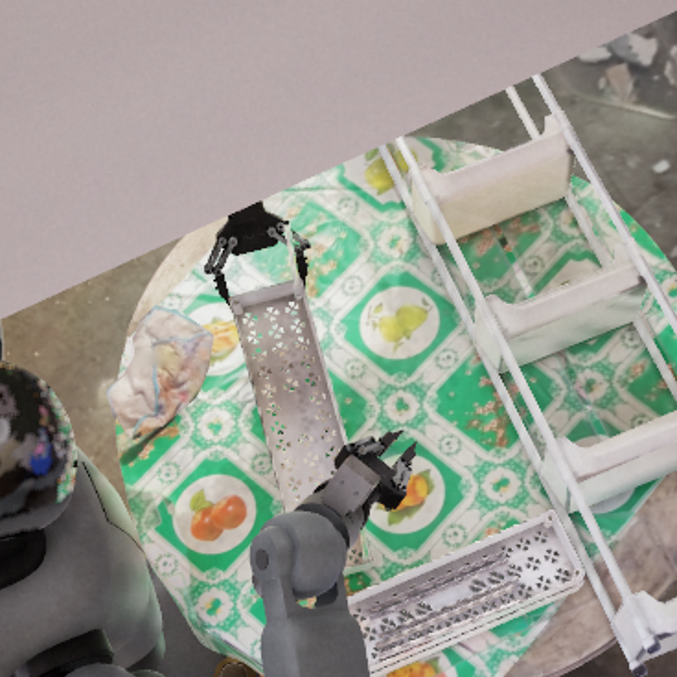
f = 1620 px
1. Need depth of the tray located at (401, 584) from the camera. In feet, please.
approximately 7.1 ft
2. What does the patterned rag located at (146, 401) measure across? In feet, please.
approximately 0.4 ft
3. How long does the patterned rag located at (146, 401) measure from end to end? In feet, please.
approximately 0.7 ft
